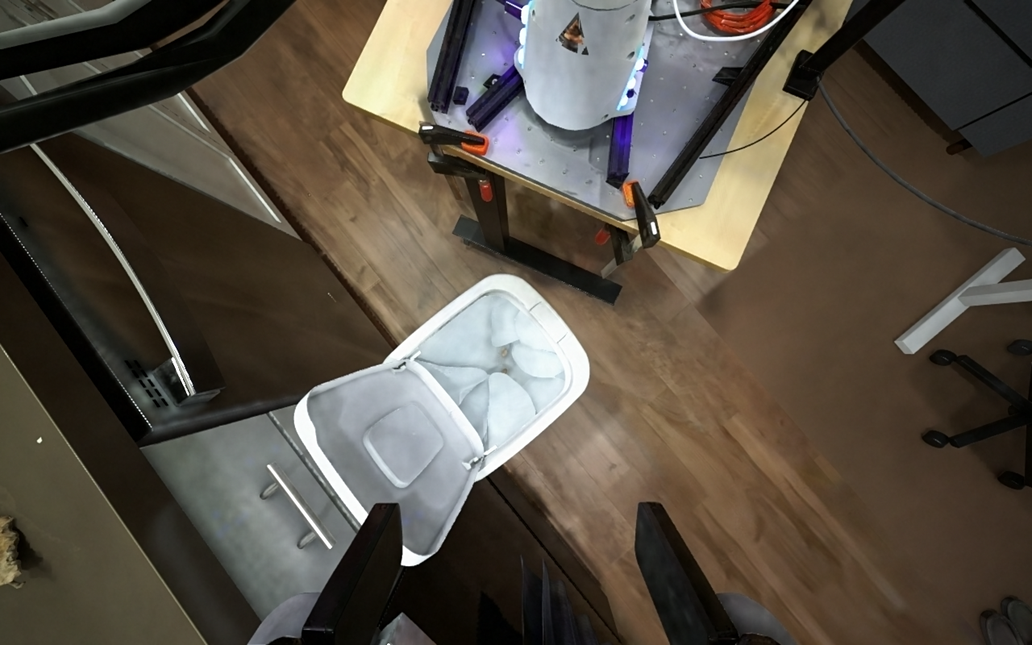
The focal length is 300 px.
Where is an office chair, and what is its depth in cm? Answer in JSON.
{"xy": [931, 439], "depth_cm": 111.8}
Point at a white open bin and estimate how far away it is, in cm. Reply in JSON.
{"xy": [473, 356], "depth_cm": 88.2}
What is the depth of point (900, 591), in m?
1.110
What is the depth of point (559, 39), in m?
0.327
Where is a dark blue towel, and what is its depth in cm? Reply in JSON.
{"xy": [546, 597], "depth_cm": 54.9}
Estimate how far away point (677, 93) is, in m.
0.468
